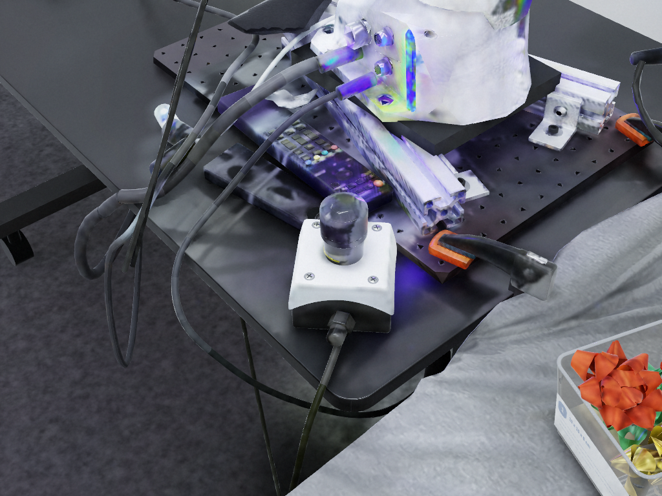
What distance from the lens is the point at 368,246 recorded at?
68.3 centimetres

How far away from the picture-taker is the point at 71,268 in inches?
69.35

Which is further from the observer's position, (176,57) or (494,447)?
(176,57)

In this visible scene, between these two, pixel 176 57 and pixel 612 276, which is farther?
pixel 176 57

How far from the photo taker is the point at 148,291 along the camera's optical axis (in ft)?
5.623

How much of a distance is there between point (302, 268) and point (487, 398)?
0.555ft

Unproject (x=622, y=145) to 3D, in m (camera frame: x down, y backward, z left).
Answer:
(-0.099, -0.839, -0.280)

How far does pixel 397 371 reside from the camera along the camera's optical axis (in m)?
0.666

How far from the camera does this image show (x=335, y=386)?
0.656m

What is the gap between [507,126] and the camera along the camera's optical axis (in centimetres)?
86.4

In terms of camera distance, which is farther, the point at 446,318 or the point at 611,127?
the point at 611,127

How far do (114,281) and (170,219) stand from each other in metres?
0.990

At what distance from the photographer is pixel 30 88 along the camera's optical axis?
0.946 m

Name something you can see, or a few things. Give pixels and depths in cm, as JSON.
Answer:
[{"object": "red bows", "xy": [619, 407], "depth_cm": 54.4}, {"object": "emergency stop box", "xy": [352, 298], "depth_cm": 66.3}]

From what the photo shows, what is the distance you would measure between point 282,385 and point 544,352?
36.34 inches

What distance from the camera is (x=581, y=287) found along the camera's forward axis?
2.326 feet

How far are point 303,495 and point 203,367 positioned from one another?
100.9 centimetres

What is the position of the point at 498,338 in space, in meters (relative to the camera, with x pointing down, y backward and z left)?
(0.071, -0.690, -0.133)
